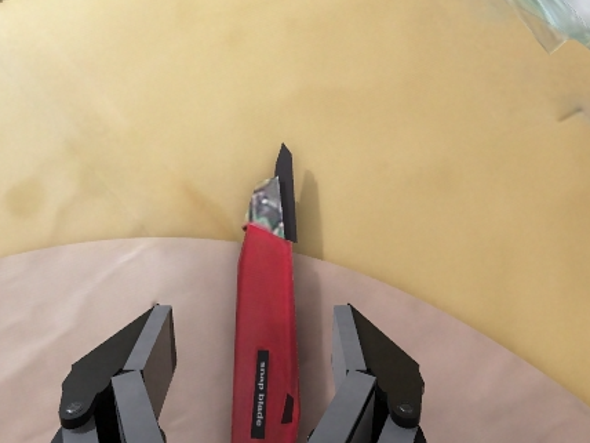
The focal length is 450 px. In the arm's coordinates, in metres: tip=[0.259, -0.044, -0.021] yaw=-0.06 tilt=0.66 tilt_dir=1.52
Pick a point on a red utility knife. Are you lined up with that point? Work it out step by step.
Red utility knife: at (265, 313)
Going straight down, the gripper lands at: (260, 333)
Gap right in the picture ≈ 0.001 m
Gap up in the picture ≈ 0.009 m
Picture right, in the arm's axes = (cos(yaw), sin(yaw)) = (cos(-0.06), sin(-0.06)) = (0.998, -0.060)
Picture up, in the arm's axes = (-sin(yaw), cos(yaw)) = (0.060, 0.998)
Move = gap right × picture right + gap up × picture up = 0.001 × (0.998, -0.060) + 0.009 × (0.060, 0.998) = (0.002, 0.009) m
Target = tip + move = (0.259, -0.044) + (0.002, 0.009) = (0.261, -0.035) m
Distance to move = √(0.002² + 0.009²) = 0.009 m
Lined up (within 0.02 m)? 0.009 < 0.02, so yes
